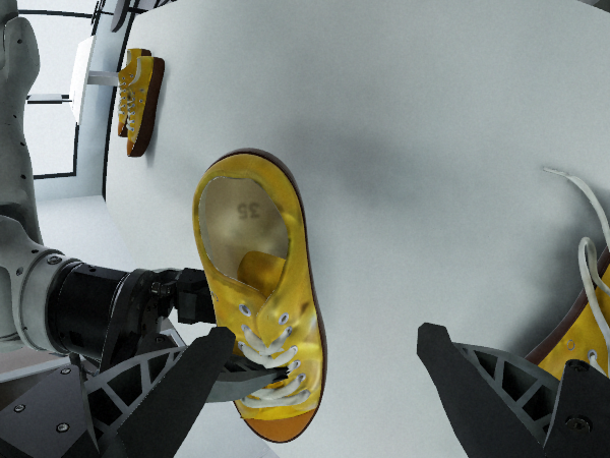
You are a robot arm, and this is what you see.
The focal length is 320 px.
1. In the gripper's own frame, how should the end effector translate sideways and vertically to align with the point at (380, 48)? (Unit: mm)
56 to the right, 197 up
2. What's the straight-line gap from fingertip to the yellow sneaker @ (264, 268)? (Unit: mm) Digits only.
53
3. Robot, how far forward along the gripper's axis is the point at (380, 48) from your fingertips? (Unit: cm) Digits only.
16.2
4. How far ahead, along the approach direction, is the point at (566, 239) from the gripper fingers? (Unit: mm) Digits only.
62
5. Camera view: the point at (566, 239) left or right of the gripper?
right
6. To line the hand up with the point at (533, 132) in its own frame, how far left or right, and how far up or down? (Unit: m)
0.157 to the right, 0.108 up
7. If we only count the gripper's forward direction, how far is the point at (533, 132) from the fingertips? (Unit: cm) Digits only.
8.0
